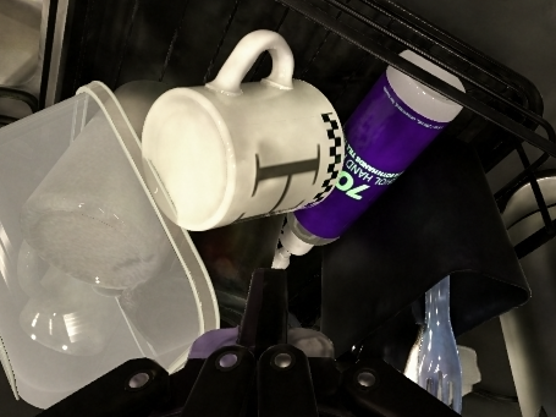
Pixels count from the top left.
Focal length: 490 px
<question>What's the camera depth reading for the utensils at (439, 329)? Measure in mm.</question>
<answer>As far as I can tell, the utensils at (439, 329) are 302 millimetres from the camera.</answer>
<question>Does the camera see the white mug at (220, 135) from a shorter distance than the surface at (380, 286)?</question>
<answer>Yes</answer>
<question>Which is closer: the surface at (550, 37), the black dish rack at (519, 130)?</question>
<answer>Of the surface at (550, 37) and the black dish rack at (519, 130), the camera is closer to the black dish rack at (519, 130).</answer>
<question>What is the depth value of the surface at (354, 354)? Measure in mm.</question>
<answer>The range from the camera to the surface at (354, 354) is 333 millimetres.</answer>
